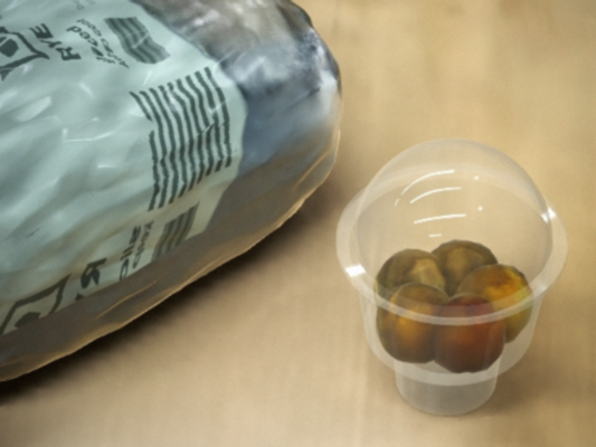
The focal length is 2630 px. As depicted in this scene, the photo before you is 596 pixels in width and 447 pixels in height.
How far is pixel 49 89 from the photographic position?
1.06 m

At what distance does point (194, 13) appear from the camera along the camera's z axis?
111.1 cm

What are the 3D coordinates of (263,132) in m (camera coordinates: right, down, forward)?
(-0.014, -0.038, 1.089)

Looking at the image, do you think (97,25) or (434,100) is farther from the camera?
(434,100)

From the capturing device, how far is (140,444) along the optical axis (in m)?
1.06

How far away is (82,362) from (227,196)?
0.09 meters

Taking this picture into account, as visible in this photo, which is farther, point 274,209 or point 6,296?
point 274,209

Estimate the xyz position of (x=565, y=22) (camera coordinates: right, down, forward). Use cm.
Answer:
(12.9, -9.7, 126.6)

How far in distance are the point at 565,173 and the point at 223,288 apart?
0.17m

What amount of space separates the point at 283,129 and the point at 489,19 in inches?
8.20

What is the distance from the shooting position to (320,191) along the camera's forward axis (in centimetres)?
117.7

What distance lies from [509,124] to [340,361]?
6.77 inches

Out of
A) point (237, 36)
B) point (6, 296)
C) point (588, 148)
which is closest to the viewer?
point (6, 296)

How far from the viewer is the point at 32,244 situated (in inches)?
40.63

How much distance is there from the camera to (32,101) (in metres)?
1.05

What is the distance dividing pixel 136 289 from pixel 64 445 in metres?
0.07

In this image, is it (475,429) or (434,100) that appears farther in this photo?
(434,100)

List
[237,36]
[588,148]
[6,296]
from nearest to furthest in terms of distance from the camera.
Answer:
[6,296] < [237,36] < [588,148]

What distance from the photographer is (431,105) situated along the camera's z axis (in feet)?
4.00

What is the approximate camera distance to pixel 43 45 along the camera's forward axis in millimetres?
1080

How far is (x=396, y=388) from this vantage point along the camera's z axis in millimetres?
1086

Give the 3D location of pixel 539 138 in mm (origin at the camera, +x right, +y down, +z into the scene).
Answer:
(111, -39, 1203)

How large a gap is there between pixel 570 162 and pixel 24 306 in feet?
0.93
